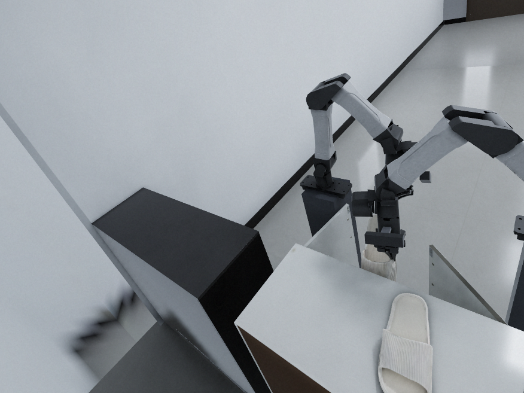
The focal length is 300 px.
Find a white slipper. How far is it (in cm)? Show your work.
Location: (399, 346)
Opposite edges: (381, 343), (429, 343)
Size in the image = 429 - 381 = 48 px
Actual size ~ 10.3 cm
Depth = focal length * actual size / size in the image = 300 * 10.3 / 48 = 64.4 cm
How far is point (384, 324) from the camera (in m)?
0.710
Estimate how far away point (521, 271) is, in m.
0.779
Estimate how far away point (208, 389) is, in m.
1.517
